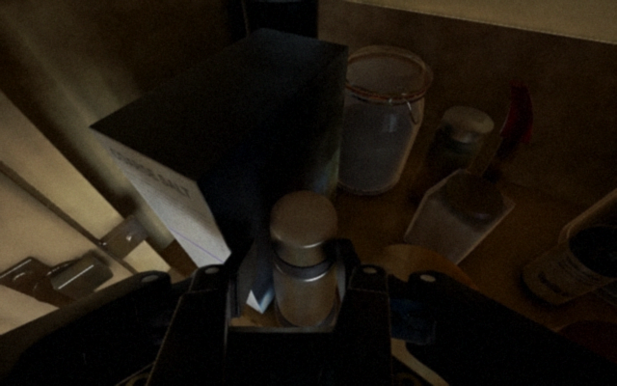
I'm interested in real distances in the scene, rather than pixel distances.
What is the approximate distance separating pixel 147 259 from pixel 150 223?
1.32 inches

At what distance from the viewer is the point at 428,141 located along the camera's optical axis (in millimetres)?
337

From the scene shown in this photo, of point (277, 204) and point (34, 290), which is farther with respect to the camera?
point (34, 290)

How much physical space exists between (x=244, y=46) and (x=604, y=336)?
0.282 metres

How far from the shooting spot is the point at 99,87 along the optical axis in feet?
0.523

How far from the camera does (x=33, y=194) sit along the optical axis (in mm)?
131

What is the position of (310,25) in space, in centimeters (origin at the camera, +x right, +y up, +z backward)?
(0.2, 13.8, -21.6)

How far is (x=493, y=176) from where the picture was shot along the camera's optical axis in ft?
0.806

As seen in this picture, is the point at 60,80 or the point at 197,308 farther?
the point at 60,80

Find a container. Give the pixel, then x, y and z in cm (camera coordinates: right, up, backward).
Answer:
(584, 272), at (19.6, -5.6, -18.5)

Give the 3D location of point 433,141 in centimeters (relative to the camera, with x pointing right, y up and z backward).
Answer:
(11.7, 4.9, -24.6)

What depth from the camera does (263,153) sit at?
129 mm

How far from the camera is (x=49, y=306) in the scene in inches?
6.57

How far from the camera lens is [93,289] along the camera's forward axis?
0.558 feet

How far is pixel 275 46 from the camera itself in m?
0.170

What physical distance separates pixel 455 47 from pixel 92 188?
32.2 cm

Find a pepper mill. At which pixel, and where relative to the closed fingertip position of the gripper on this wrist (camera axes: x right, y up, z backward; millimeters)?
(290, 224), offset (-1, 20, 27)

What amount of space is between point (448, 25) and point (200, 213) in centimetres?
27.8

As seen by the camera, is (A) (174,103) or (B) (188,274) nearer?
(A) (174,103)
